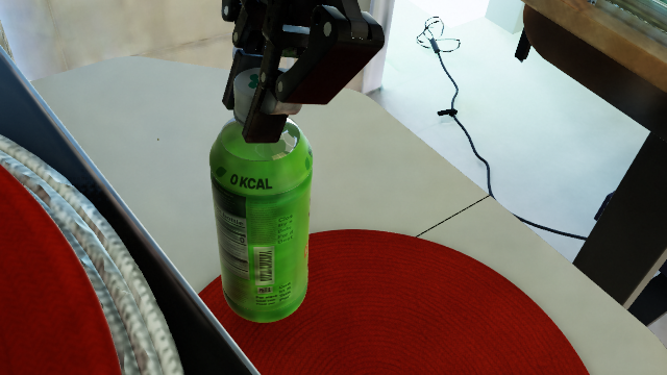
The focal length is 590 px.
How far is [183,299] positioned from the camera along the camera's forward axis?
17.4cm

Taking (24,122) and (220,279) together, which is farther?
(220,279)

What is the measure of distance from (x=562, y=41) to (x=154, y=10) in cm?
108.0

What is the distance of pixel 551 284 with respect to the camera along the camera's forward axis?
0.564 meters

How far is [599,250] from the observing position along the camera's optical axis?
2.918ft

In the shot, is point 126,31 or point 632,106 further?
point 126,31

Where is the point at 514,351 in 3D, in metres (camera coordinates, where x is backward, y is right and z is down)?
(-0.506, 0.156, 0.142)

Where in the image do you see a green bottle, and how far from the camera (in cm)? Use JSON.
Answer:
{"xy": [278, 200], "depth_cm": 35.8}

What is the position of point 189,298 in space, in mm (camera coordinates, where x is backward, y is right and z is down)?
(-174, -43, 33)

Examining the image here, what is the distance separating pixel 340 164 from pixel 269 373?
26.3 cm

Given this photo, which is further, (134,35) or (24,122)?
(134,35)

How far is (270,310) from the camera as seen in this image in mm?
440

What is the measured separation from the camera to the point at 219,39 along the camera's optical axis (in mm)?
1667

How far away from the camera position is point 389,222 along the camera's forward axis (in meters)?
0.604

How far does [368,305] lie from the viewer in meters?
0.527

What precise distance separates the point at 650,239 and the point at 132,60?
74.0 centimetres

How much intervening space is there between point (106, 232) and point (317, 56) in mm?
124

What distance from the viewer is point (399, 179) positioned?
65.0cm
